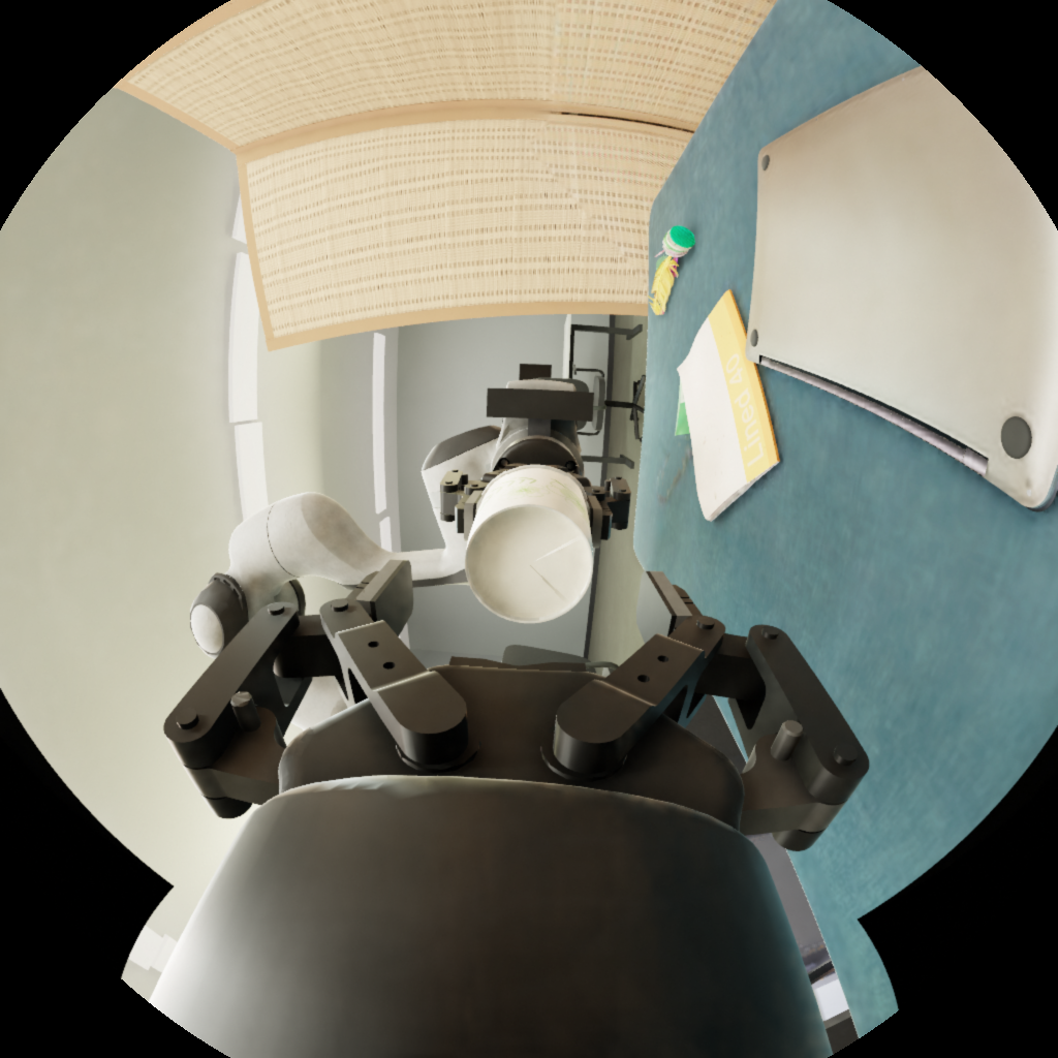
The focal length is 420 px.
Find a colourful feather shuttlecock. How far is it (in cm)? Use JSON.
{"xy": [673, 247], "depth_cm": 44.9}
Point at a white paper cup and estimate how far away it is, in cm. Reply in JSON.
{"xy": [516, 582], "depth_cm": 17.6}
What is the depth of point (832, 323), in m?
0.192
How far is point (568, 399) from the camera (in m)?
0.339
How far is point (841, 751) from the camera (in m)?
0.054
